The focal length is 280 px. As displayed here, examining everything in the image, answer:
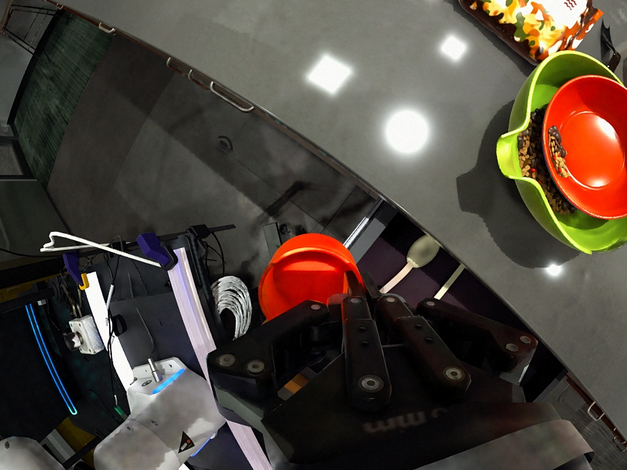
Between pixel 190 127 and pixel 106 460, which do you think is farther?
pixel 190 127

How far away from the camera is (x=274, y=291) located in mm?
178

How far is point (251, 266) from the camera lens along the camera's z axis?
50.99 inches

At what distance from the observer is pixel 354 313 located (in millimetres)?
112

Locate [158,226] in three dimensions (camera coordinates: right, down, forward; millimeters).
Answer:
(-852, -49, 1378)

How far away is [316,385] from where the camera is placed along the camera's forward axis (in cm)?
7.6

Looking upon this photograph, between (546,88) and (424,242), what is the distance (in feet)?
0.856

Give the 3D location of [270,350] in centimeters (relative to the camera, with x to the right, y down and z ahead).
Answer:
(-1.4, 3.9, 8.7)

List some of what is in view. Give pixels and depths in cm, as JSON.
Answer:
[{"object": "spoon", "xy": [422, 251], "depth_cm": 37.5}]

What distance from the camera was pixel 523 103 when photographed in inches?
6.22

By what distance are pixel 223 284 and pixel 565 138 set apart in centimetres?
58.3

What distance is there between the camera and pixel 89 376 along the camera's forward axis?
1.783ft

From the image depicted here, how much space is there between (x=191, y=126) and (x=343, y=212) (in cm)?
89.5

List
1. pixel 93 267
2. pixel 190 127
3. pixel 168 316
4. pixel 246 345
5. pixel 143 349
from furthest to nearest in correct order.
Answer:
pixel 190 127 > pixel 93 267 > pixel 143 349 > pixel 168 316 > pixel 246 345

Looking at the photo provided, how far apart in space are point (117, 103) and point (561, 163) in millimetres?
2082

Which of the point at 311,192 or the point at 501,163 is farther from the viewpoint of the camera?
the point at 311,192

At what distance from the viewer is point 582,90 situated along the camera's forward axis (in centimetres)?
16.1

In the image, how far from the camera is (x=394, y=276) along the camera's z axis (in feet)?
1.295
